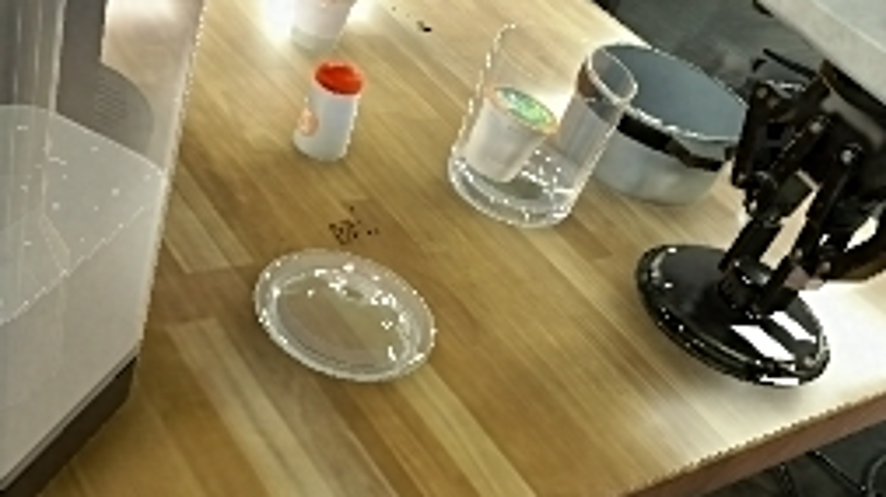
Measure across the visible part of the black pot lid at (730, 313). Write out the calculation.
Actual span ≈ 11.6 cm
Edges: (662, 245), (801, 384)
Span in the image = √((801 − 662)² + (384 − 245)²) = 197 px
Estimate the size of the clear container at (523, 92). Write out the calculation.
Actual span ≈ 12.5 cm
Edges: (490, 214), (578, 39)
Span in the image = √((578 − 490)² + (214 − 39)²) = 196 px
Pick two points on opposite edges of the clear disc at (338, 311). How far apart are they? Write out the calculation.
Actual span ≈ 9.2 cm
Edges: (262, 274), (427, 356)
Span in the image = √((427 − 262)² + (356 − 274)²) = 184 px
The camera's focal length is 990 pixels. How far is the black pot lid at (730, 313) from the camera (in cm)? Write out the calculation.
Depth = focal length × actual span ÷ span in the image = 990 × 11.6 ÷ 197 = 58.3 cm
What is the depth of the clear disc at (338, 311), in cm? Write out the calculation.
Depth = focal length × actual span ÷ span in the image = 990 × 9.2 ÷ 184 = 49.5 cm
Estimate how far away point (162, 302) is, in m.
0.481
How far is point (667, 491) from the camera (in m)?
0.506
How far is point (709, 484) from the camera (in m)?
0.539
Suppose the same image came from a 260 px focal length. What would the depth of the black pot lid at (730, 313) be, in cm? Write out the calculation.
Depth = focal length × actual span ÷ span in the image = 260 × 11.6 ÷ 197 = 15.3 cm
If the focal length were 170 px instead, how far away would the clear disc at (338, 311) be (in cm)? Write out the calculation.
Depth = focal length × actual span ÷ span in the image = 170 × 9.2 ÷ 184 = 8.5 cm
